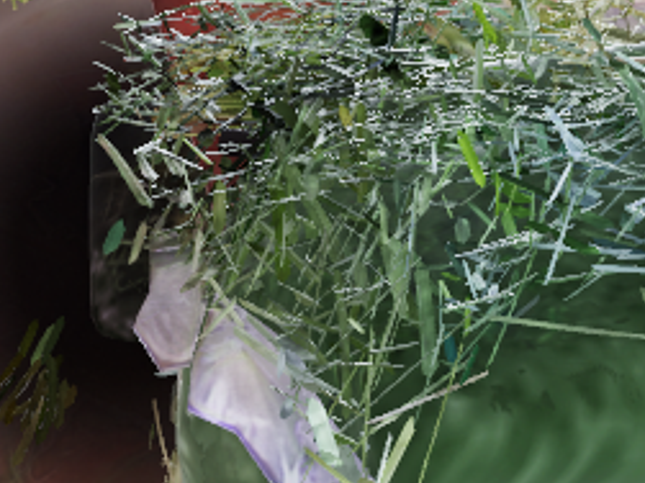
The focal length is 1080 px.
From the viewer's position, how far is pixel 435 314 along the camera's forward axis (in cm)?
60.0

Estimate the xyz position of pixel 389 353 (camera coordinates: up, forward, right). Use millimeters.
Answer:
(-59, 578, 35)

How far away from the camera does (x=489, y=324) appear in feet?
1.885

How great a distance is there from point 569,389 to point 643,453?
0.178 feet

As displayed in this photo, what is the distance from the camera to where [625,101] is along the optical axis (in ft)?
2.539

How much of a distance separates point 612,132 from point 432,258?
19.7 centimetres

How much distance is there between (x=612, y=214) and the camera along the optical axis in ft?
2.204

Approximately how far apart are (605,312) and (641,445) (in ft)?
0.237

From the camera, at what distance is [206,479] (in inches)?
29.04

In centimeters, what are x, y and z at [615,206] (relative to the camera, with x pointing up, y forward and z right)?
(2.2, 67.9, 18.1)

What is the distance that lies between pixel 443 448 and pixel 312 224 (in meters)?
0.174

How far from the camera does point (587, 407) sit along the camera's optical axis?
55.6cm

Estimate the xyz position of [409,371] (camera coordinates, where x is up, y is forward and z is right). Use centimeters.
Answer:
(-6.5, 55.2, 4.4)

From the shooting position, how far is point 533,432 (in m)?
0.549

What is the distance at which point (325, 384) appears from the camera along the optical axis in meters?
0.597

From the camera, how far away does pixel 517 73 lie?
2.655 feet
